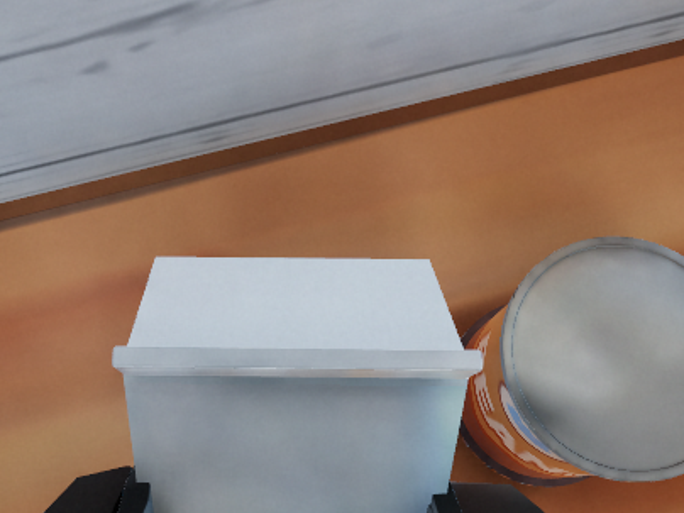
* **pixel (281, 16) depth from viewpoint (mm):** 178
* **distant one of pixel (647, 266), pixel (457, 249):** pixel (457, 249)
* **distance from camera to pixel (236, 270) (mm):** 125
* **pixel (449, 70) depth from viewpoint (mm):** 227
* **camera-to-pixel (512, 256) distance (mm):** 231
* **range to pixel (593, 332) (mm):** 168
